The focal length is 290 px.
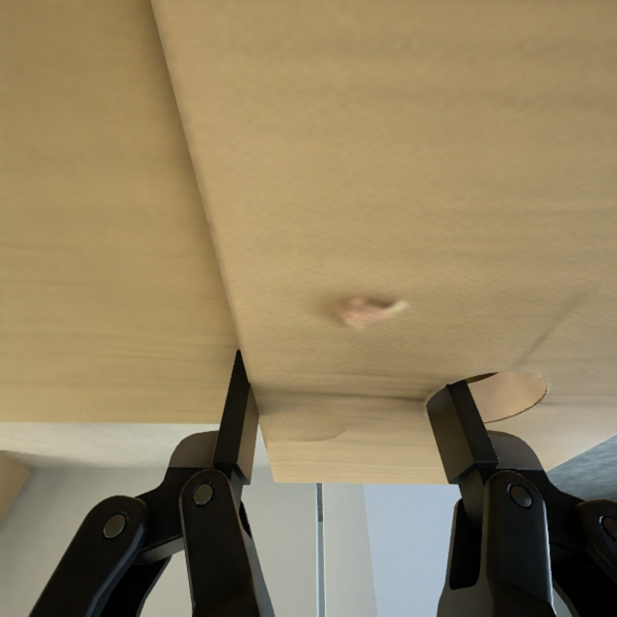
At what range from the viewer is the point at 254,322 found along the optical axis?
7.2cm

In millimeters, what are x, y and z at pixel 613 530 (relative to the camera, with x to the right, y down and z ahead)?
(66, 48, 64)

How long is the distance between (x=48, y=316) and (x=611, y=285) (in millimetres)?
155

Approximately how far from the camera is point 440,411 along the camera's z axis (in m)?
0.096

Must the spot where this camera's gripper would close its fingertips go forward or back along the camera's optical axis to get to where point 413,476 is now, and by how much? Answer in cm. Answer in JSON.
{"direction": "forward", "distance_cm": 4.7}

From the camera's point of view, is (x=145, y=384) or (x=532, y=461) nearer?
(x=532, y=461)

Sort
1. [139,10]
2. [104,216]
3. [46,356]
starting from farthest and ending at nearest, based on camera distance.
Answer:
[46,356] → [104,216] → [139,10]

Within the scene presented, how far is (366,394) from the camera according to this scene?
3.80 inches

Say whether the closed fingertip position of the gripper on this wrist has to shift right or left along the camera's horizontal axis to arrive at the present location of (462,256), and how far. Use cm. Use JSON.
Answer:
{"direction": "right", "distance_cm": 1.8}

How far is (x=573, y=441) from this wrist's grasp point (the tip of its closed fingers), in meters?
0.106

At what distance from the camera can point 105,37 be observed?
1.90 inches

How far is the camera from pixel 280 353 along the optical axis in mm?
81

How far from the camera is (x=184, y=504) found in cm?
6.8

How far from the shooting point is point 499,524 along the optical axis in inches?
2.54

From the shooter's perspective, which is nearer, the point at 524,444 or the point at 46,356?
the point at 524,444

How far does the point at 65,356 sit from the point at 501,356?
150mm

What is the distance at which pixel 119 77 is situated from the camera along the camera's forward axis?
0.052 m

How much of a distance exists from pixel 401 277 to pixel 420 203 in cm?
1.6

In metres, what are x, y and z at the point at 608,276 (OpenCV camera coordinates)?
(0.062, -0.007, 0.061)

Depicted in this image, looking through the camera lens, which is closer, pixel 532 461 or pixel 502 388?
pixel 532 461

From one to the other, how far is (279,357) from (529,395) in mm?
90

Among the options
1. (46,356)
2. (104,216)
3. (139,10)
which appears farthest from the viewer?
(46,356)

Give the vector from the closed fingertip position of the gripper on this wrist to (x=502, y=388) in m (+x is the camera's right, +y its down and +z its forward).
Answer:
(0.063, 0.013, 0.000)

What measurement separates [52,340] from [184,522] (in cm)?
8.5

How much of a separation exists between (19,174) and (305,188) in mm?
65

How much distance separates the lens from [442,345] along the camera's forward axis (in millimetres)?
78

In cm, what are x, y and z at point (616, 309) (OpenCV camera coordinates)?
(7.1, 0.0, 6.8)
